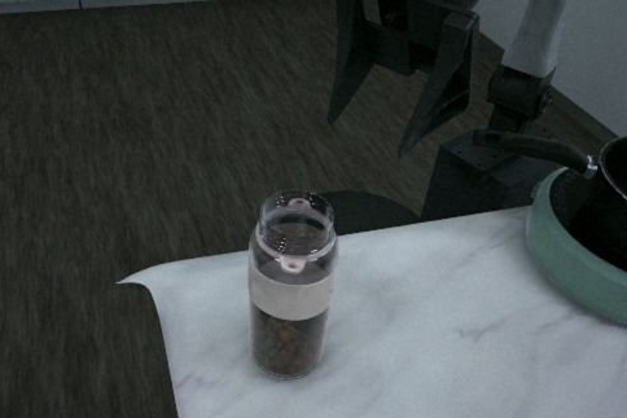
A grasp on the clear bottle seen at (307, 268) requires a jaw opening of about 79 millimetres.
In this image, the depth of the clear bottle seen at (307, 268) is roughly 485 millimetres.
